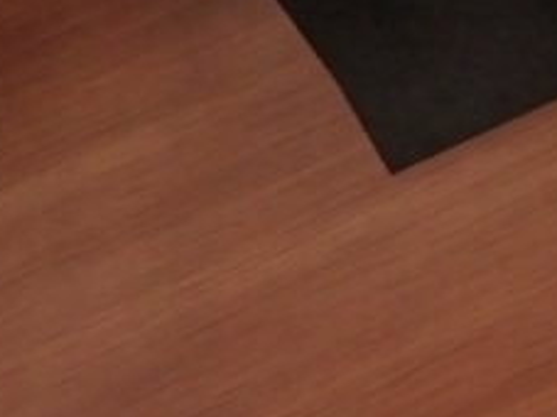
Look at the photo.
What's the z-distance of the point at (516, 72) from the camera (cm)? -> 18
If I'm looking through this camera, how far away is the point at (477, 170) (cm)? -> 18
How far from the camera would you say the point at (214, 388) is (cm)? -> 17
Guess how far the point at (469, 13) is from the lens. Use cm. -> 18
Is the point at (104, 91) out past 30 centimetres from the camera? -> No.
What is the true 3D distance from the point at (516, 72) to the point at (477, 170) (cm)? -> 2
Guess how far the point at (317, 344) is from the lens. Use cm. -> 17
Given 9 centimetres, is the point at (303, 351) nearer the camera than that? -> No.
